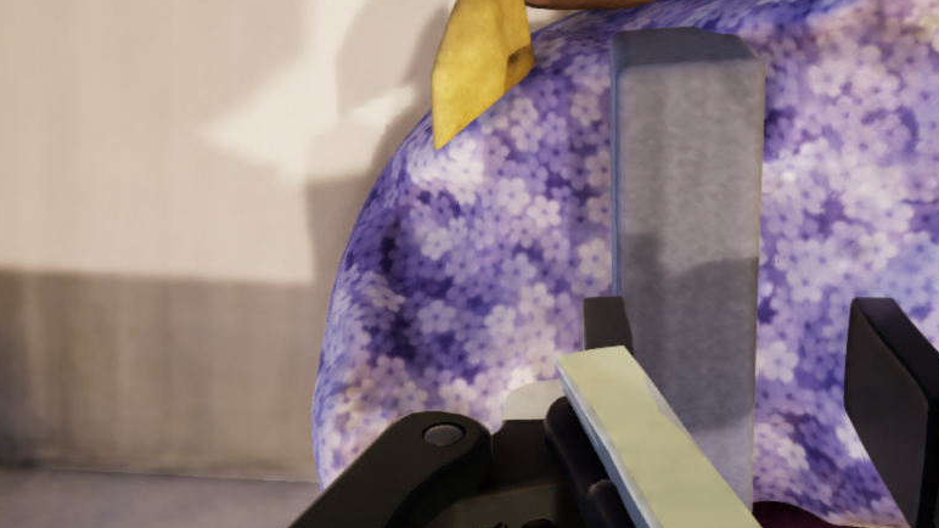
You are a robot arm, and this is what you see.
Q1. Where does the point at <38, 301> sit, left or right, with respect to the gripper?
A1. left

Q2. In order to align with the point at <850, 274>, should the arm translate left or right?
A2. right

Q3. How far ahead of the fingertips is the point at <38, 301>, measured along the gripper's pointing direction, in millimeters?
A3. 128 mm

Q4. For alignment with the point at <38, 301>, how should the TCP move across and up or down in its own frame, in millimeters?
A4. left by 199 mm, down by 44 mm

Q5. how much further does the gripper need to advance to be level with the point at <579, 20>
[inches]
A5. 4.9 in

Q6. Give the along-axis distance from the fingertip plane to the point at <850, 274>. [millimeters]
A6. 49 mm

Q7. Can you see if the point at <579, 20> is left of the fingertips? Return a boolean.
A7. true

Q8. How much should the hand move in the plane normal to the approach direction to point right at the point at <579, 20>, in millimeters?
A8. left by 26 mm, up by 47 mm

